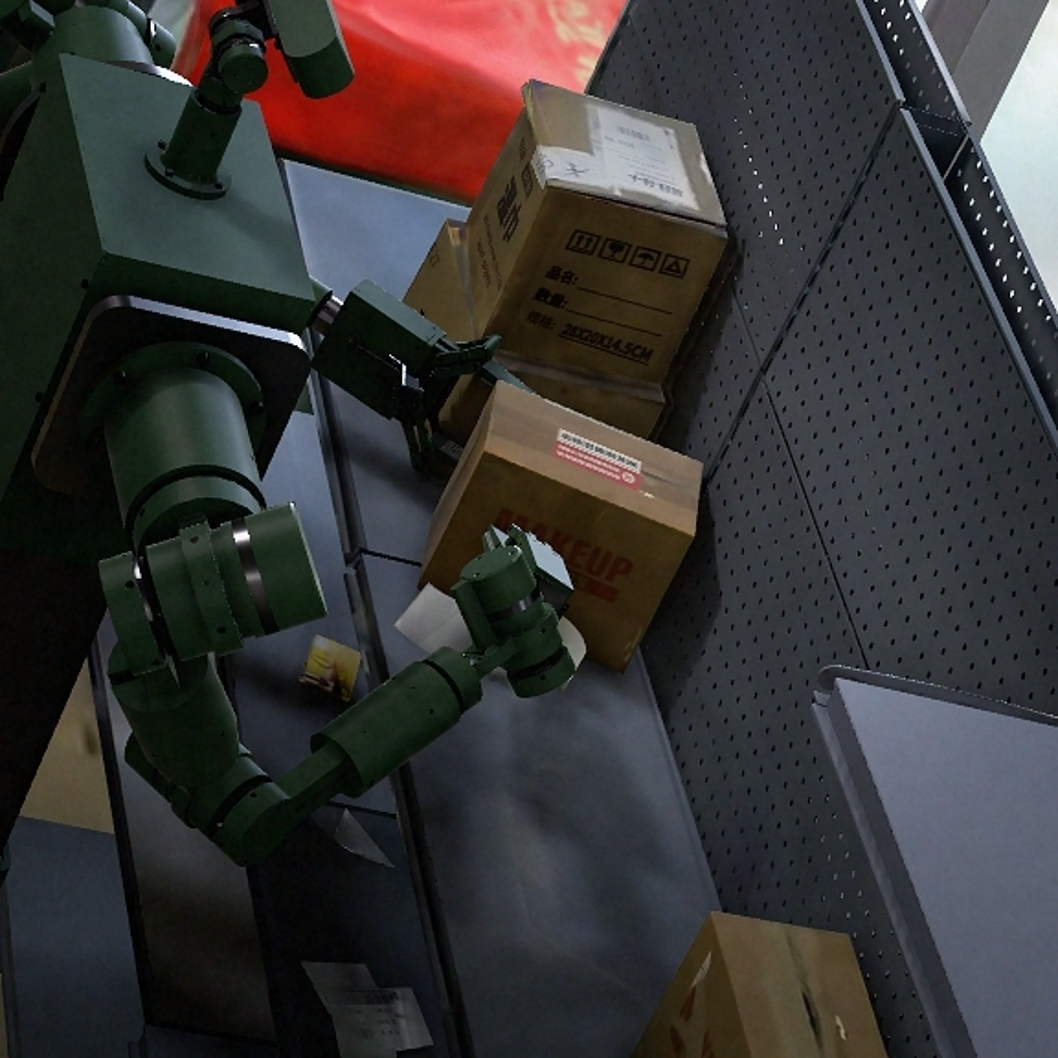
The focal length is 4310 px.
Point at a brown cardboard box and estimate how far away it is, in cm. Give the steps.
Pixel: (641, 247)
Opposite edges: (559, 361), (631, 107)
Size in pixels = sqrt((631 - 559)^2 + (361 - 107)^2) = 264 px
Physical size: about 26.7 cm
Distance from the camera = focal length * physical size / size in pixels = 4310 * 26.7 / 264 = 435.9 cm
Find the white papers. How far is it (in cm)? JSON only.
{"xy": [351, 992], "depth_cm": 392.5}
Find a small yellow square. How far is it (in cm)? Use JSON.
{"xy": [337, 676], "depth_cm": 432.5}
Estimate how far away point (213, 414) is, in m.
3.243
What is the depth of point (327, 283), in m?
4.354
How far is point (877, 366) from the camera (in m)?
3.745
